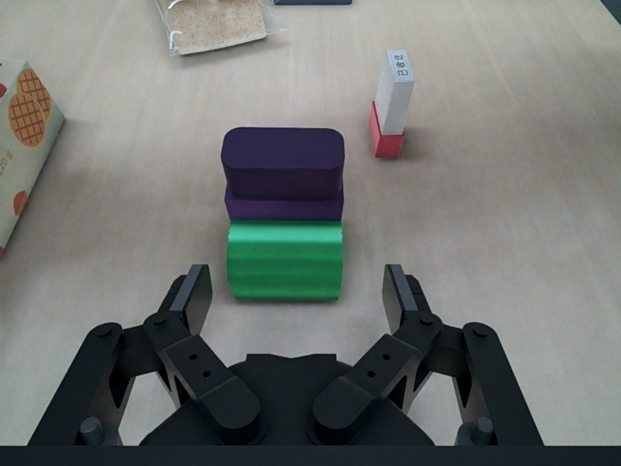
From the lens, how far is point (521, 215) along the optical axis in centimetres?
26.5

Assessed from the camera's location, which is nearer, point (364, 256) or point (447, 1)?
point (364, 256)

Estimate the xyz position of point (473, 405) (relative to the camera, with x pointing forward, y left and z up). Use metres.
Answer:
(0.124, -0.053, -0.056)

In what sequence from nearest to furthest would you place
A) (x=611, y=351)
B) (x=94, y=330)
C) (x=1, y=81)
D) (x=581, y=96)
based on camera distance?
(x=94, y=330)
(x=611, y=351)
(x=1, y=81)
(x=581, y=96)

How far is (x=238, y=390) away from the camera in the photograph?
10.9cm

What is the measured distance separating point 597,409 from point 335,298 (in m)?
0.146

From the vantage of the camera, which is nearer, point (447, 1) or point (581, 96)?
point (581, 96)

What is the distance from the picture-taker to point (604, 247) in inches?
9.94

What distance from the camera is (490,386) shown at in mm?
119

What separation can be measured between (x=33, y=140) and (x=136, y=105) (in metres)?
0.081

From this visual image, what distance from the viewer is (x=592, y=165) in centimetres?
29.1

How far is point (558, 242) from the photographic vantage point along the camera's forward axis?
25.4 cm

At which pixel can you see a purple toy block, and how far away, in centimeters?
(257, 166), 18.1 centimeters

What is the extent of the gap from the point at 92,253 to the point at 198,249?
0.218ft

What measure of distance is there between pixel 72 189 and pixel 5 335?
0.104 metres

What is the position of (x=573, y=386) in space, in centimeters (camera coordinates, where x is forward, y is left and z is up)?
(20.6, -14.0, -8.2)

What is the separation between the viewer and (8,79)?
0.252 meters

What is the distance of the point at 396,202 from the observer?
0.270 meters
